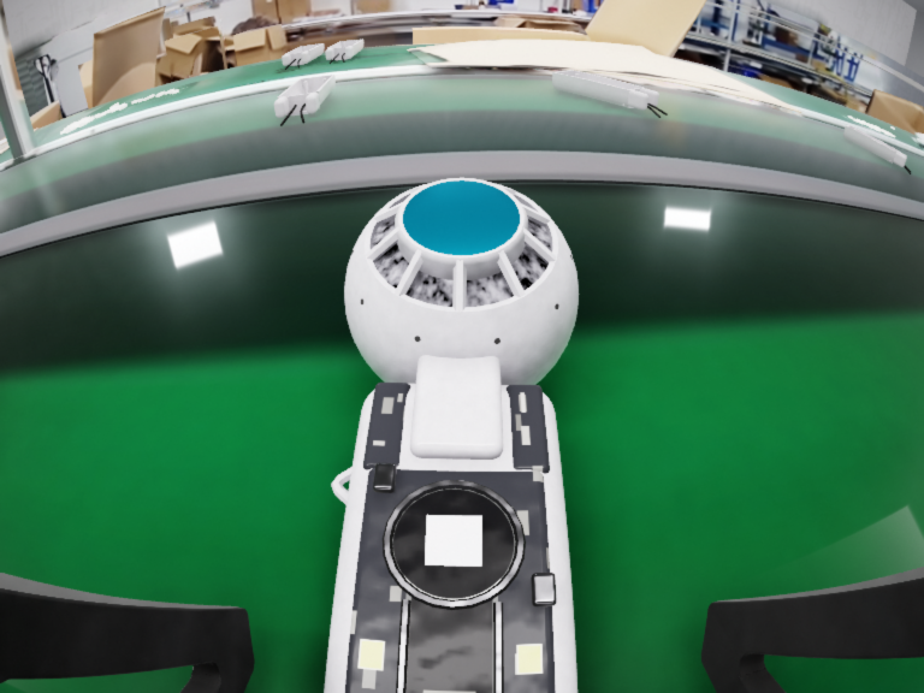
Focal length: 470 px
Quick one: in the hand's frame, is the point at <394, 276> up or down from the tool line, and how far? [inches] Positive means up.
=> 3.1
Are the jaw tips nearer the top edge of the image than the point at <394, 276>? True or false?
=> false
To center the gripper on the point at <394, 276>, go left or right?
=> left
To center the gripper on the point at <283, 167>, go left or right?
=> left
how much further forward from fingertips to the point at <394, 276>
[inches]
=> 0.9
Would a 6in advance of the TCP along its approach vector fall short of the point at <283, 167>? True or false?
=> true
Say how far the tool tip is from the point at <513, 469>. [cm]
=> 3.8
